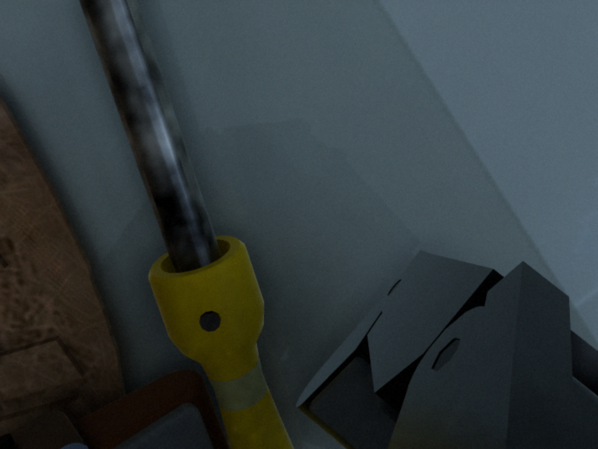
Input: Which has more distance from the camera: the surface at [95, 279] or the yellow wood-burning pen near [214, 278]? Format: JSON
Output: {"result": "surface at [95, 279]"}
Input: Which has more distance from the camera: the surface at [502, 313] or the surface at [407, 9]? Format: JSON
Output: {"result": "surface at [407, 9]"}
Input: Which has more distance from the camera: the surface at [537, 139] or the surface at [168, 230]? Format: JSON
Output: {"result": "surface at [537, 139]"}
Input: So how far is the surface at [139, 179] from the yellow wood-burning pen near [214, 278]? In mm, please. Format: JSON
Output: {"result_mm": 44}
